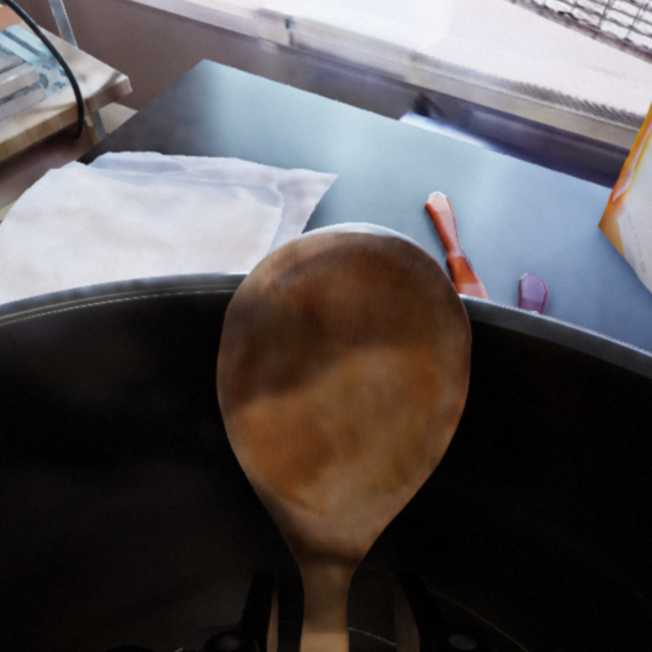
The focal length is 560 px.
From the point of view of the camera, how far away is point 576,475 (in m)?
0.122

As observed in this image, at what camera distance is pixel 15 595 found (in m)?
0.149

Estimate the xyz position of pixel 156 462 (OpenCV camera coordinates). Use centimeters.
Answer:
(-4.3, 3.4, 14.1)

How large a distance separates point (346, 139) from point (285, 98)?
98 millimetres

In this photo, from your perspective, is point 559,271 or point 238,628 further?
point 559,271

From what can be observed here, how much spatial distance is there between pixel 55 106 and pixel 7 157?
8.0 centimetres

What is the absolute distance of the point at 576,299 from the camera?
46.3cm

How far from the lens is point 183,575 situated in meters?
0.185

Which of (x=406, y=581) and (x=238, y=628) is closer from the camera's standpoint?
(x=238, y=628)

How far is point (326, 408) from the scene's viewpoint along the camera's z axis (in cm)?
11.9

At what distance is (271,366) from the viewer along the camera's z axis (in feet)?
0.357

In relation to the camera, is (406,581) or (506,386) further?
(406,581)

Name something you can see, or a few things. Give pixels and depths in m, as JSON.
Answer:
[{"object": "orange plastic knife", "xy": [464, 282], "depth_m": 0.465}, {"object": "wooden spoon", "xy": [358, 417], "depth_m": 0.119}]

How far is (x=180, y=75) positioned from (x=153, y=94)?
149 mm

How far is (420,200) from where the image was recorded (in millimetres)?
528

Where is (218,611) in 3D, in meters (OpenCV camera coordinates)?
(-0.040, 0.106, 0.211)

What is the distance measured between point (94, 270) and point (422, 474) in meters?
0.396

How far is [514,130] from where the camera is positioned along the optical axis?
115.3 cm
